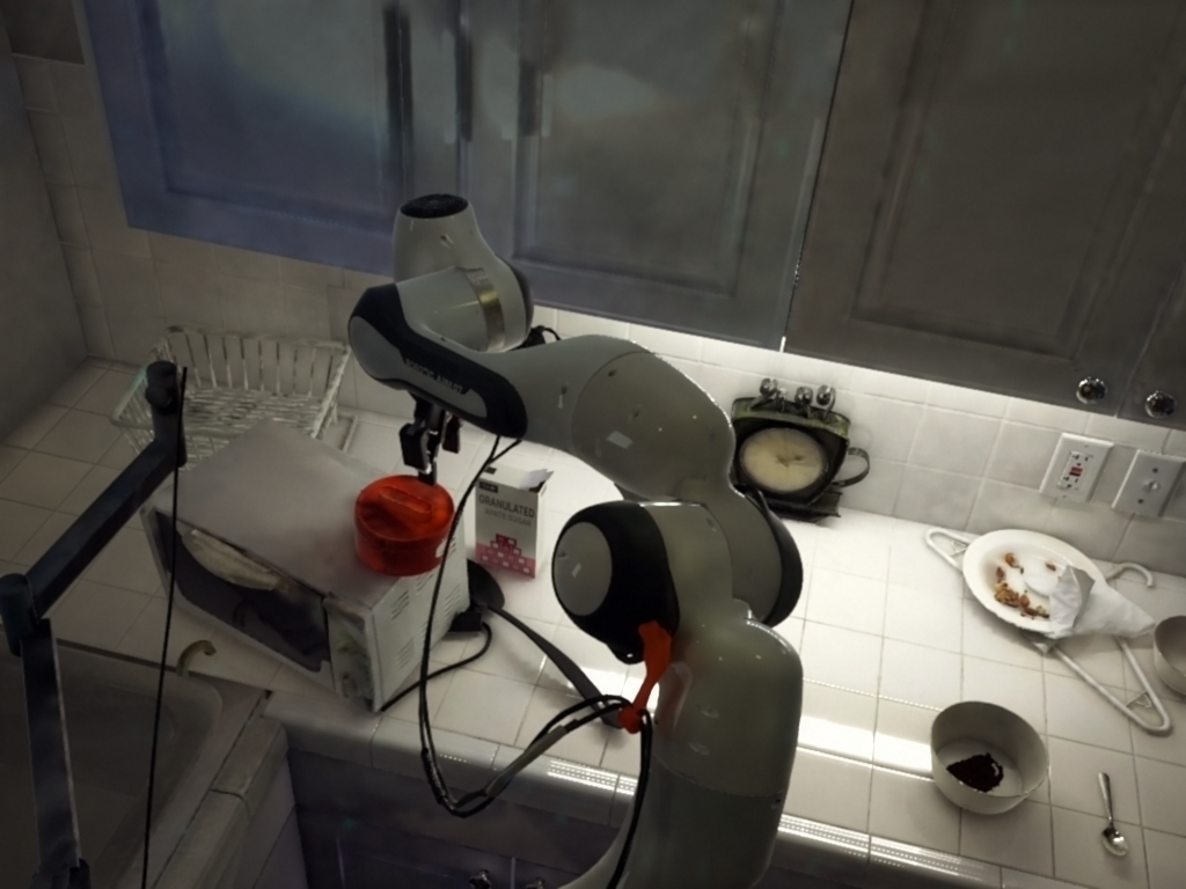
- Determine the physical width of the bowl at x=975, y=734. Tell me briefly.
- Maybe 0.14 m.
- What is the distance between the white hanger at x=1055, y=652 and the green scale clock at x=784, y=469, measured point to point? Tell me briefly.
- Roughly 0.46 m.
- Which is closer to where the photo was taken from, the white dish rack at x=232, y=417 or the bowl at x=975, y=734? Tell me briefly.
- The bowl is nearer the lens.
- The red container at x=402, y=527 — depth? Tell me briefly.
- About 1.48 m.
